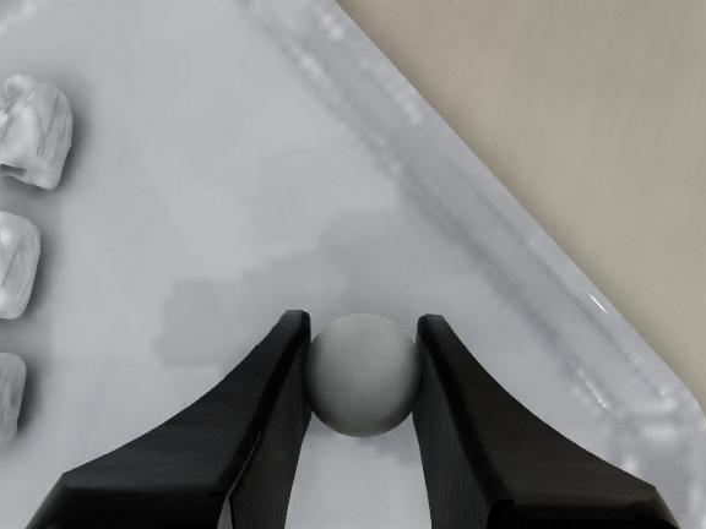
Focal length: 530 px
Which lies at the greater depth: pixel (299, 50) or pixel (620, 435)?
A. pixel (620, 435)
B. pixel (299, 50)
=> B
What's the 3D distance pixel (641, 361) to pixel (299, 50)?
A. 140 mm
B. 82 mm
=> A
Any idea how far pixel (705, 452) is from pixel (479, 196)?
A. 345 mm
B. 89 mm
C. 140 mm
D. 220 mm
=> B
Where along the depth axis is pixel (33, 158), counting from the camera?
A. 319 mm
B. 75 mm
C. 154 mm
=> C
How far is pixel (641, 361) from where the picture was taken?
A. 139 mm
B. 213 mm
C. 328 mm
D. 90 mm
=> A
